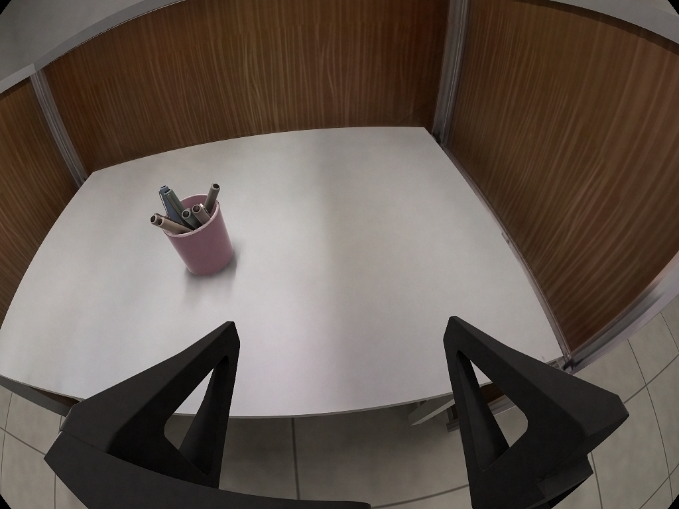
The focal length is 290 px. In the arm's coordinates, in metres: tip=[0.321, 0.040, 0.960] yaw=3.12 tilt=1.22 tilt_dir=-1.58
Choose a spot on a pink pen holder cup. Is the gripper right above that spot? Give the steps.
Pink pen holder cup: at (205, 258)
Where the gripper would land: (342, 446)
Offset right in the image ≈ -0.196 m
Offset up in the image ≈ 0.198 m
Image right, in the arm's axes = (cos(yaw), sin(yaw)) = (cos(3.12), sin(3.12)) = (-1.000, 0.022)
Image up, in the arm's axes = (-sin(yaw), cos(yaw)) = (-0.022, -1.000)
Move = offset right × image right + offset up × image up = -0.196 × (-1.000, 0.022) + 0.198 × (-0.022, -1.000) = (0.192, -0.202) m
New position = tip + move = (0.321, 0.040) + (0.192, -0.202) = (0.513, -0.162) m
Length of the move = √(0.192² + (-0.202)²) = 0.279 m
Lined up (within 0.02 m)? 0.279 ≥ 0.02, so no
